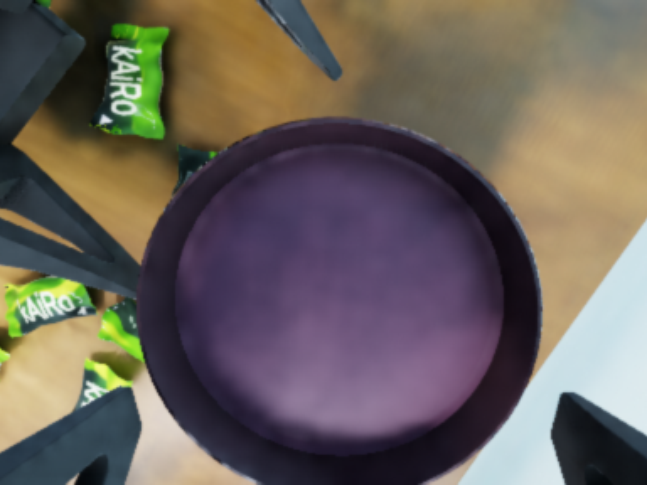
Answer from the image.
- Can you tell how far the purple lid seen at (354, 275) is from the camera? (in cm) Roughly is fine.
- approximately 11cm
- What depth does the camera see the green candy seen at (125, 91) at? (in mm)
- approximately 184mm
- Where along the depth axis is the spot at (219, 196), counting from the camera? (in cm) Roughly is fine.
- approximately 11cm
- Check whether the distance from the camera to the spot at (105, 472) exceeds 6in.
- no
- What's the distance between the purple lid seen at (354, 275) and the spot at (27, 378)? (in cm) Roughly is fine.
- approximately 20cm
